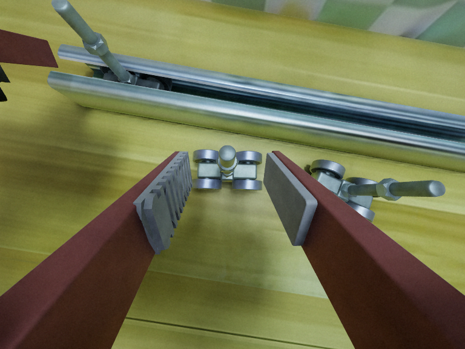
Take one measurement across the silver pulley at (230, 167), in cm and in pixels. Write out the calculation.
Actual size ~ 6.5 cm
Opposite edges: (197, 167), (256, 168)
Apparent size = sqrt((256 - 197)**2 + (168 - 167)**2) = 59 px
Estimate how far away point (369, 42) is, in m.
0.215
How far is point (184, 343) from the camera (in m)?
0.155
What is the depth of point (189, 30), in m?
0.206
